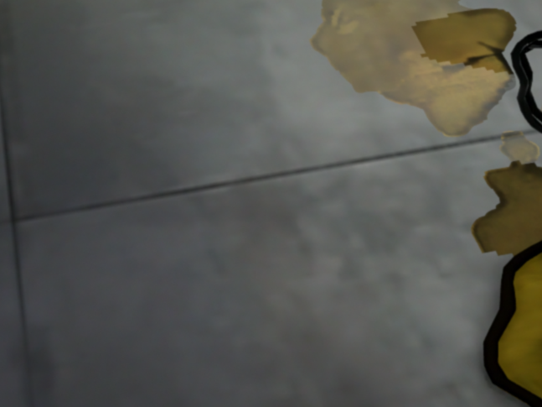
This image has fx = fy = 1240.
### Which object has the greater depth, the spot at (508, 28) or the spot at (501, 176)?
the spot at (508, 28)

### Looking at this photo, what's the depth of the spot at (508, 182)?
711 mm

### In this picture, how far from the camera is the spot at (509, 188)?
707 mm

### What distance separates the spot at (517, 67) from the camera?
474 mm

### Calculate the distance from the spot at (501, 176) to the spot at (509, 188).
11 mm

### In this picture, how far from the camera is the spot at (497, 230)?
682 mm

